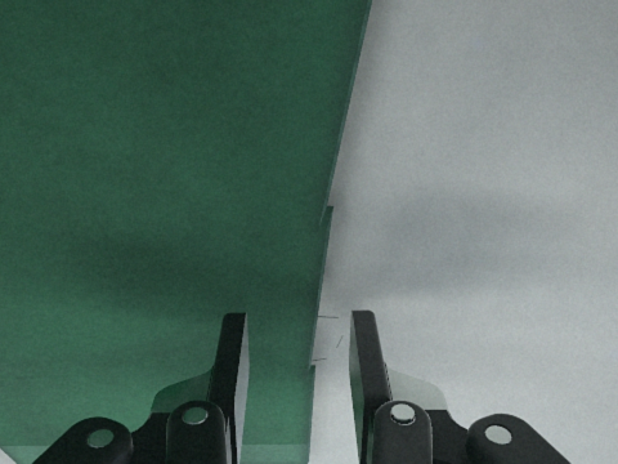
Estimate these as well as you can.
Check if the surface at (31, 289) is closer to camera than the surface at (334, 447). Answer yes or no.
yes
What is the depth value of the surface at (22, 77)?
12.1 cm
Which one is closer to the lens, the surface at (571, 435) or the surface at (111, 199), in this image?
the surface at (111, 199)
